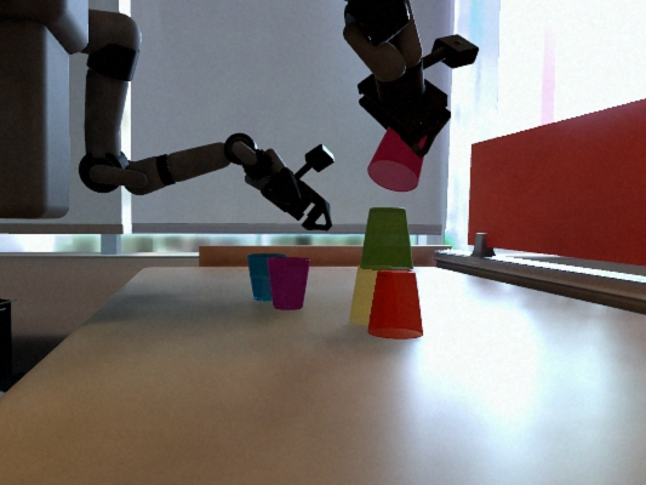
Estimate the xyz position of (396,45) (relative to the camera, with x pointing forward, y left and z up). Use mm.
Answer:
(637, -83, 222)

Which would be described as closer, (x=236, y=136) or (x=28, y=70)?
(x=28, y=70)

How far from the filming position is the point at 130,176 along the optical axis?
1099mm

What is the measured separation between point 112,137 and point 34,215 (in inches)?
13.55

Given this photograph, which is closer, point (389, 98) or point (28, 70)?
point (389, 98)

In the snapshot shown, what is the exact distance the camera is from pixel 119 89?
3.477 feet

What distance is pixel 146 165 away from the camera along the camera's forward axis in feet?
3.673

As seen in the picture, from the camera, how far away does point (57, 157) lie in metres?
0.854

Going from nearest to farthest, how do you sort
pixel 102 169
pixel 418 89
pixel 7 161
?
pixel 418 89
pixel 7 161
pixel 102 169

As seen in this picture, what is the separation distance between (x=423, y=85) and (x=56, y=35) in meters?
0.566

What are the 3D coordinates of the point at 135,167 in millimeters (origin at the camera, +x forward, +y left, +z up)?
(1120, 381, 151)

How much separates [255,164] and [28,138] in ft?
1.413

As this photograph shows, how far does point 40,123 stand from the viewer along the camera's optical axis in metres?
0.787

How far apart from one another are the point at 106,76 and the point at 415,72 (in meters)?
0.657

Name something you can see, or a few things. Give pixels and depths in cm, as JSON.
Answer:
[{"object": "red plastic cup", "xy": [392, 296], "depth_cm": 75.5}, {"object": "green plastic cup", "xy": [383, 226], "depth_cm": 78.6}, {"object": "purple plastic cup", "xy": [290, 269], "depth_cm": 95.0}]

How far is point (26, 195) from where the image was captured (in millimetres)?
782

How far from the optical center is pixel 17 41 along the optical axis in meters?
0.771

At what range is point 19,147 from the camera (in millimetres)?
777
